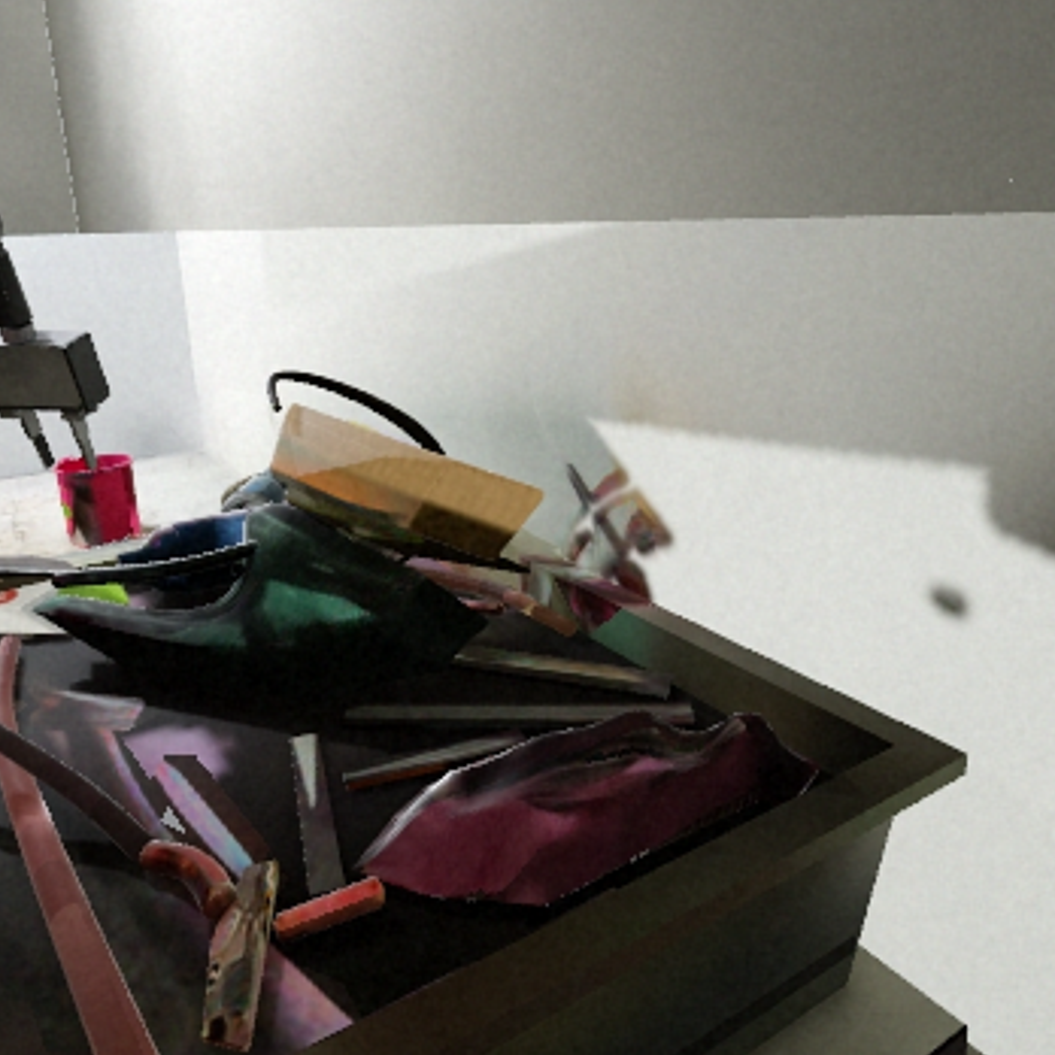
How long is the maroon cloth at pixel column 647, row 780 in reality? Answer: approximately 0.207 m
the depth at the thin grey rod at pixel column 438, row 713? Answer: approximately 0.546 m
